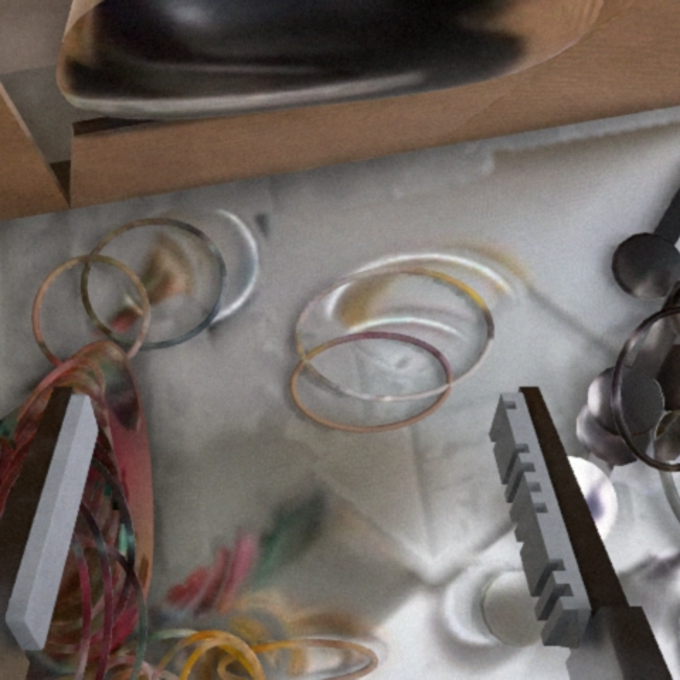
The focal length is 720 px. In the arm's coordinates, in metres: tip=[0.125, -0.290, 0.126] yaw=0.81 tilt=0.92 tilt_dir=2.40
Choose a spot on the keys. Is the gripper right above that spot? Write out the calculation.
Keys: pixel (616, 431)
Going straight down, the gripper lands at: (297, 422)
Error right in the picture ≈ 0.075 m
Error up in the picture ≈ -0.002 m
Picture right, in the arm's axes = (cos(yaw), sin(yaw)) = (cos(0.81), sin(0.81)) = (0.689, 0.724)
Picture up, in the arm's axes = (-sin(yaw), cos(yaw)) = (-0.724, 0.689)
Move = error right · picture right + error up · picture up = 0.075 · (0.689, 0.724) + (-0.002) · (-0.724, 0.689) = (0.053, 0.053) m
Goal = tip + move = (0.125, -0.290) + (0.053, 0.053) = (0.178, -0.237) m
Distance to move = √(0.053² + 0.053²) = 0.075 m
Lined up (within 0.02 m)? 0.075 ≥ 0.02, so no
